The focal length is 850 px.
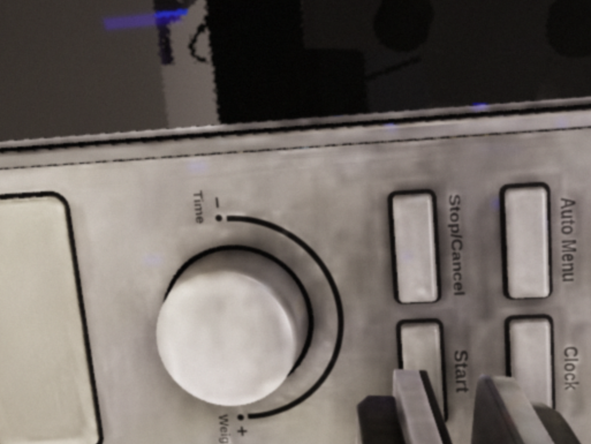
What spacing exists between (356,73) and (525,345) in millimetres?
64

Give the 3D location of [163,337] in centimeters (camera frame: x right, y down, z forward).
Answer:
(-2.7, 2.3, 17.1)

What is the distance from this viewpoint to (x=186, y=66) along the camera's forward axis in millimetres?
171

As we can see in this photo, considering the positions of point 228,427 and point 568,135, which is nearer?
point 568,135

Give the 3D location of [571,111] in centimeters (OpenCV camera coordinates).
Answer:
(5.3, -2.1, 16.3)

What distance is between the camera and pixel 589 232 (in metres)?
0.168

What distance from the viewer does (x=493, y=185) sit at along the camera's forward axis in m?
0.168

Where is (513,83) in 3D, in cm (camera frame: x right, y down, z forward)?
(4.2, -2.6, 16.3)

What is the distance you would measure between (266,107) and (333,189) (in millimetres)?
21

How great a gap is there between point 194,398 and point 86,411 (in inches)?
1.00

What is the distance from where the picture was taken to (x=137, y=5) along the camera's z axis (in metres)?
0.169

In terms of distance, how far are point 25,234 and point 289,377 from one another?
6.5 centimetres

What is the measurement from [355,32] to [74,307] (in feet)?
0.277

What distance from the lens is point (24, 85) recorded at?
176 millimetres

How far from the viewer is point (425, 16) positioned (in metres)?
0.163

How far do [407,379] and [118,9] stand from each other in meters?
0.091

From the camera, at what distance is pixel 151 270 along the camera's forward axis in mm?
182

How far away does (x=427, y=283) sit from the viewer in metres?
0.172

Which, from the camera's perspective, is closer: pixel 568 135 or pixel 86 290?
pixel 568 135

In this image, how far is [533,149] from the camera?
0.166 metres
